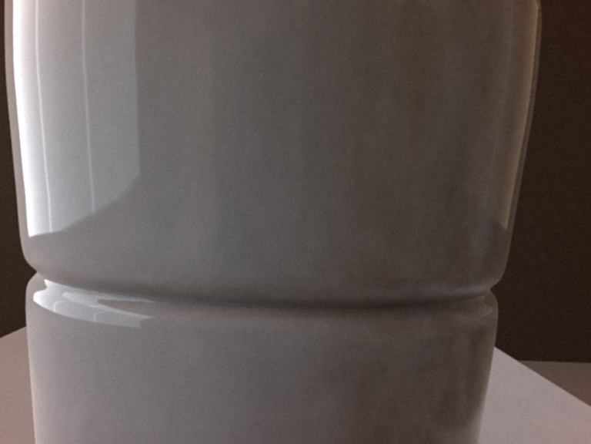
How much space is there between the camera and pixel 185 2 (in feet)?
0.13

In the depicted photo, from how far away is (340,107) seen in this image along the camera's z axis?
4.2 centimetres

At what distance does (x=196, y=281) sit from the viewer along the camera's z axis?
43 millimetres

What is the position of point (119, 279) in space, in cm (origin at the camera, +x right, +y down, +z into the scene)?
(-1.5, 0.5, 4.6)

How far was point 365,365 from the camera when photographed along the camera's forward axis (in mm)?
45

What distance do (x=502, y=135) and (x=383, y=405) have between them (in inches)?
1.09

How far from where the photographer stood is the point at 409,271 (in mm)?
46

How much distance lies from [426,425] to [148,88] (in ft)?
0.13

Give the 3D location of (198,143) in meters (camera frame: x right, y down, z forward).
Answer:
(-0.008, -0.006, 0.042)

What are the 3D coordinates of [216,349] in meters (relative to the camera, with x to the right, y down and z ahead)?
(-0.007, 0.011, 0.044)

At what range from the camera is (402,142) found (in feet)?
0.14

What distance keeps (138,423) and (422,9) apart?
0.04m

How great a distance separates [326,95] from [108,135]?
19mm

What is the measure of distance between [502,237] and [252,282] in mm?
28

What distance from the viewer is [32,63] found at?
0.159ft

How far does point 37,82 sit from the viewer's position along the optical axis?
48 millimetres

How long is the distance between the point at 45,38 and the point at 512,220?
0.05 meters

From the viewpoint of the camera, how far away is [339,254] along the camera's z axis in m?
0.04
